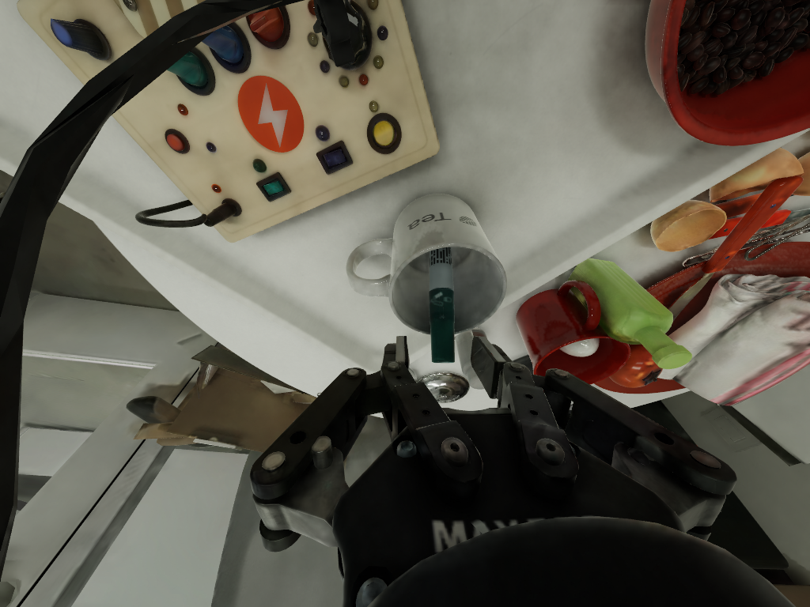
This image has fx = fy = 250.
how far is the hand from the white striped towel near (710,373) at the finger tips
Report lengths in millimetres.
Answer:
376
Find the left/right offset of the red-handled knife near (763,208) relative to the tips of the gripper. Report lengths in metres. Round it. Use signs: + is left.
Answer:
-0.25
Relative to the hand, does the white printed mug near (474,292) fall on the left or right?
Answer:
right
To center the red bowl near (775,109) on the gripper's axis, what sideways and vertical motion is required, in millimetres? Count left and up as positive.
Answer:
[-206, 147]
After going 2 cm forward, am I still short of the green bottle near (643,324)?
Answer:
yep
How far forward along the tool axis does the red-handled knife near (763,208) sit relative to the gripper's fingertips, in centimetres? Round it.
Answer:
5
